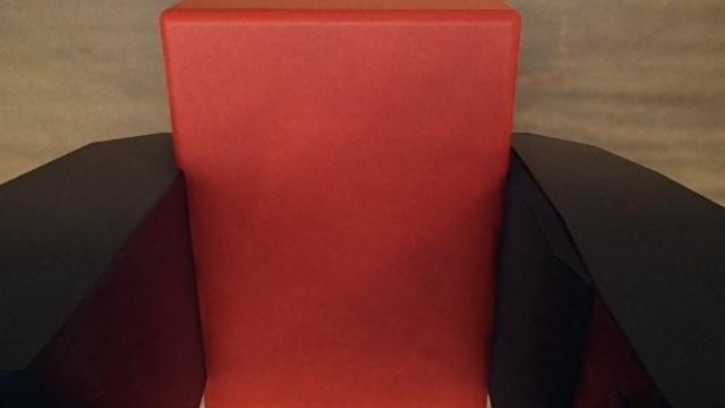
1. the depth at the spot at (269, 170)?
61 millimetres.
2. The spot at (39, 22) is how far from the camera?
127 millimetres.
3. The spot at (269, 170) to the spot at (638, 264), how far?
32 millimetres.
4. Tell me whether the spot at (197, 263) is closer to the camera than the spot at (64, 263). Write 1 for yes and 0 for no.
0
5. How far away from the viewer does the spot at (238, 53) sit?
57 millimetres.
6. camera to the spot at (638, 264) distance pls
44 millimetres.
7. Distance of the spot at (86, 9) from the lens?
126 millimetres.
